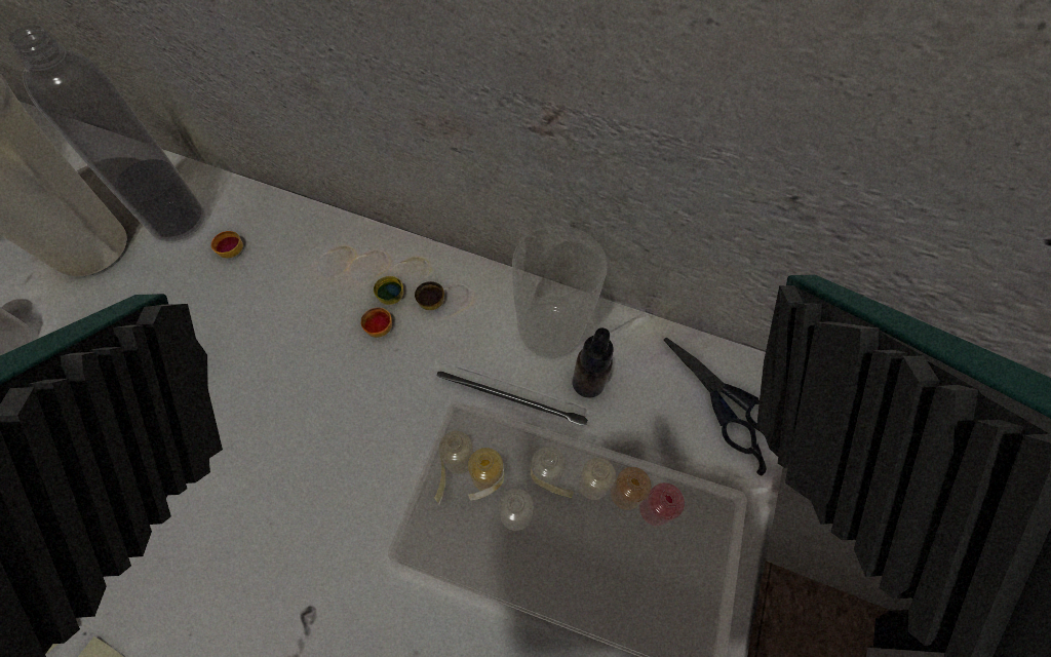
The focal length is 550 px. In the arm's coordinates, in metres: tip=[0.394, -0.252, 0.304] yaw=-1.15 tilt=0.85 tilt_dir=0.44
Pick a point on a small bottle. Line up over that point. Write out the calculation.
Small bottle: at (626, 486)
Going straight down, the gripper lands at: (511, 571)
Gap right in the image ≈ 0.085 m
Gap up in the image ≈ 0.050 m
Image right, in the arm's axes = (cos(yaw), sin(yaw)) = (cos(-1.15), sin(-1.15)) = (0.408, -0.913)
Image up, in the arm's axes = (-sin(yaw), cos(yaw)) = (0.913, 0.408)
Move = gap right × image right + gap up × image up = 0.085 × (0.408, -0.913) + 0.050 × (0.913, 0.408) = (0.080, -0.057) m
Goal = tip + move = (0.394, -0.252) + (0.080, -0.057) = (0.474, -0.309) m
Distance to move = √(0.080² + (-0.057)²) = 0.098 m
Lined up to begin with (within 0.02 m)? 0.098 ≥ 0.02, so no
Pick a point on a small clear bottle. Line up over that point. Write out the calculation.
Small clear bottle: at (544, 472)
Going straight down, the gripper lands at: (511, 571)
Gap right in the image ≈ 0.027 m
Gap up in the image ≈ 0.062 m
Image right, in the arm's axes = (cos(yaw), sin(yaw)) = (cos(-1.15), sin(-1.15)) = (0.408, -0.913)
Image up, in the arm's axes = (-sin(yaw), cos(yaw)) = (0.913, 0.408)
Move = gap right × image right + gap up × image up = 0.027 × (0.408, -0.913) + 0.062 × (0.913, 0.408) = (0.068, 0.001) m
Goal = tip + move = (0.394, -0.252) + (0.068, 0.001) = (0.462, -0.251) m
Distance to move = √(0.068² + 0.001²) = 0.068 m
Lined up to begin with (within 0.02 m)? 0.068 ≥ 0.02, so no
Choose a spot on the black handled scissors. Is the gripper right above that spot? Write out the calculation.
Black handled scissors: at (715, 383)
Going straight down, the gripper lands at: (511, 571)
Gap right in the image ≈ 0.180 m
Gap up in the image ≈ 0.140 m
Image right, in the arm's axes = (cos(yaw), sin(yaw)) = (cos(-1.15), sin(-1.15)) = (0.408, -0.913)
Image up, in the arm's axes = (-sin(yaw), cos(yaw)) = (0.913, 0.408)
Move = gap right × image right + gap up × image up = 0.180 × (0.408, -0.913) + 0.140 × (0.913, 0.408) = (0.201, -0.107) m
Goal = tip + move = (0.394, -0.252) + (0.201, -0.107) = (0.595, -0.359) m
Distance to move = √(0.201² + (-0.107)²) = 0.228 m
Lined up (within 0.02 m)? 0.228 ≥ 0.02, so no
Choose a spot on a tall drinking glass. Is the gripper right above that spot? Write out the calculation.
Tall drinking glass: at (556, 288)
Going straight down, the gripper lands at: (511, 571)
Gap right in the image ≈ 0.049 m
Gap up in the image ≈ 0.225 m
Image right, in the arm's axes = (cos(yaw), sin(yaw)) = (cos(-1.15), sin(-1.15)) = (0.408, -0.913)
Image up, in the arm's axes = (-sin(yaw), cos(yaw)) = (0.913, 0.408)
Move = gap right × image right + gap up × image up = 0.049 × (0.408, -0.913) + 0.225 × (0.913, 0.408) = (0.225, 0.047) m
Goal = tip + move = (0.394, -0.252) + (0.225, 0.047) = (0.619, -0.205) m
Distance to move = √(0.225² + 0.047²) = 0.230 m
Lined up (within 0.02 m)? 0.230 ≥ 0.02, so no
